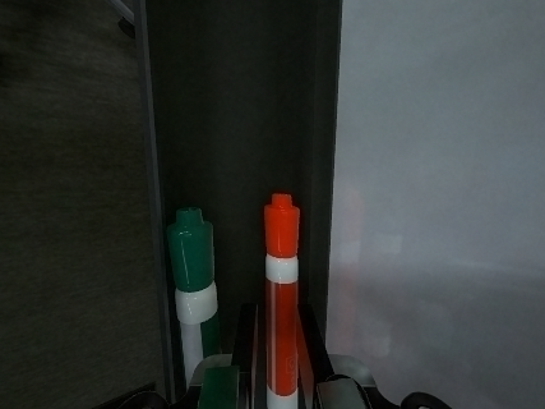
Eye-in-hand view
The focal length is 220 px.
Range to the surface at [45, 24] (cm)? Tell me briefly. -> Somewhere near 64.9 cm.
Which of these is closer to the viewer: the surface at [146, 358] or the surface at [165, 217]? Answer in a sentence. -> I'd say the surface at [165, 217].
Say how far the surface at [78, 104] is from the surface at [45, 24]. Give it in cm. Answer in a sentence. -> That's roughly 22.3 cm.
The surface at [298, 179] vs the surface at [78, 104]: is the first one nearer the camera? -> yes
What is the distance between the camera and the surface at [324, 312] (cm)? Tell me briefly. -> 12.6 cm.
